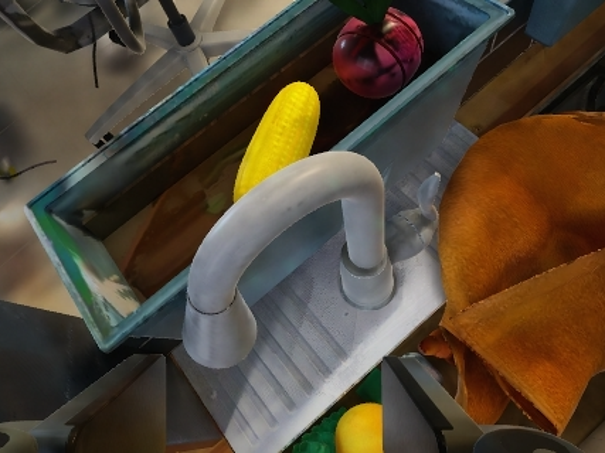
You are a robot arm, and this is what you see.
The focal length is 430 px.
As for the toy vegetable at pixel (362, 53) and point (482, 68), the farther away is point (482, 68).
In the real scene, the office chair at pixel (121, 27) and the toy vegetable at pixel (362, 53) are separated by 23.8 in, point to point.
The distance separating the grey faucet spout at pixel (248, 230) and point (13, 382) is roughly 4.8 in.
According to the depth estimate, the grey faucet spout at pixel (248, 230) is 5.8 in from the camera.
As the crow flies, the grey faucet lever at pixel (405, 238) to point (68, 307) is 39.1 in.
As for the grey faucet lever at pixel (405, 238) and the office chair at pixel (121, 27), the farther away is the office chair.
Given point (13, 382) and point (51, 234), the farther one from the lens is point (51, 234).
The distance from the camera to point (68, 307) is 40.7 in.
